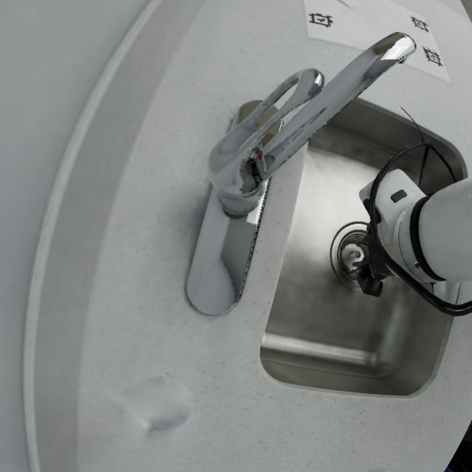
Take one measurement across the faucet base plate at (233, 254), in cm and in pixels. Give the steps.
True size ≈ 5.7 cm
Opposite edges: (199, 235), (254, 249)
Apparent size = √((254 − 199)² + (249 − 235)²) = 57 px
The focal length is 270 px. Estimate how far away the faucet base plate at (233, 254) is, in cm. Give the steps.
Distance = focal length × true size / apparent size = 270 × 5.7 / 57 = 27.0 cm
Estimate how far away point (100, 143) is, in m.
0.222
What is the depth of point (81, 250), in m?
0.242
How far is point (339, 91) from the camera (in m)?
0.181
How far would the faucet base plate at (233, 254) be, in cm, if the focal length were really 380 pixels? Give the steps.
Distance = focal length × true size / apparent size = 380 × 5.7 / 57 = 38.0 cm
